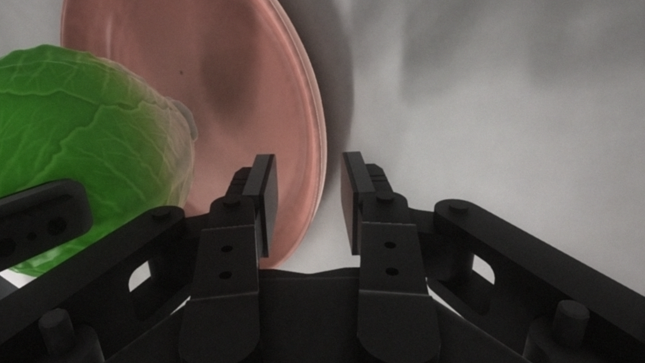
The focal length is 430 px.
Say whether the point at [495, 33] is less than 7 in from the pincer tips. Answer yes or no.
Yes.
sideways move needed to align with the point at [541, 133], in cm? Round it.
Best guess: 9 cm right.
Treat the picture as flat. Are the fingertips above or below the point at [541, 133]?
In the picture, the fingertips are below the point at [541, 133].
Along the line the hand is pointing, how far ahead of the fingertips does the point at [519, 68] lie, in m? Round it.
Roughly 0.02 m ahead of the tips.
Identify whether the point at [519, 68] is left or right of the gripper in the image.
Right, that's it.
